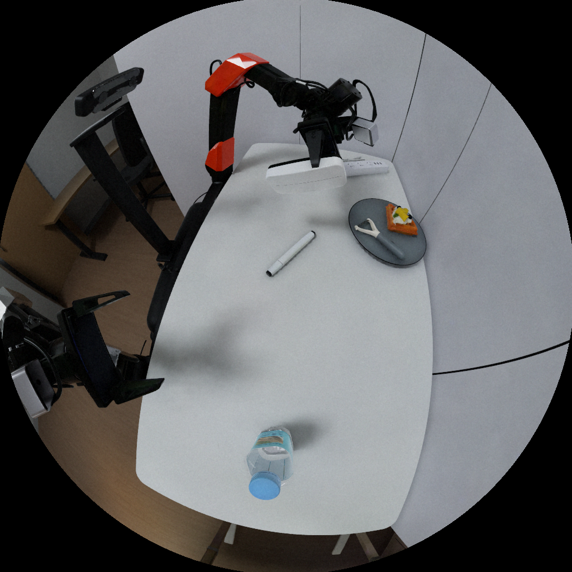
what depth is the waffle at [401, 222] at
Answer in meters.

0.424m.

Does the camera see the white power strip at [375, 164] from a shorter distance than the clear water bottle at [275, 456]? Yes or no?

No.

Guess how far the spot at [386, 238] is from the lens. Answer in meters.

0.421m.

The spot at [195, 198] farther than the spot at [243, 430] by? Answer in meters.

0.768m.

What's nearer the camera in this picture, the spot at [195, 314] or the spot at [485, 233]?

The spot at [485, 233].

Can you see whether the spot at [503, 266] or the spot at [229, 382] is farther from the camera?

The spot at [229, 382].

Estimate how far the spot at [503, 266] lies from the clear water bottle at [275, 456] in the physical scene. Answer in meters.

0.413m.

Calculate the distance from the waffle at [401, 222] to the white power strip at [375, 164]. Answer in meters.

0.311m.

